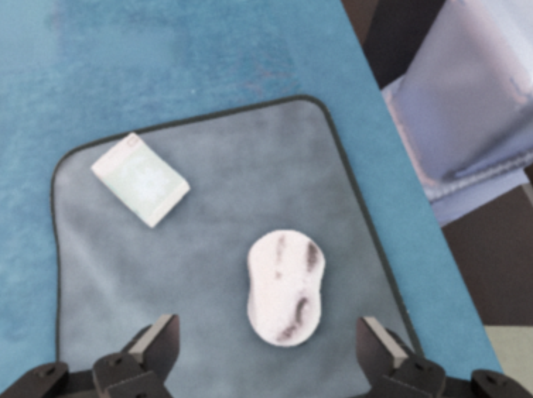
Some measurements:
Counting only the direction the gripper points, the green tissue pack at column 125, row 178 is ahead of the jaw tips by 0.131 m.
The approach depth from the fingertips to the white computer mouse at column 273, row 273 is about 0.085 m.
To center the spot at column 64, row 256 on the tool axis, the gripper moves 0.189 m left and 0.011 m up.
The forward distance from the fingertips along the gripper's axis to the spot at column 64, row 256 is 0.120 m.
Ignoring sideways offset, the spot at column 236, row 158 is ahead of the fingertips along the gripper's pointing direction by 0.162 m.
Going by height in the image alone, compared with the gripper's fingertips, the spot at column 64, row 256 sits higher.
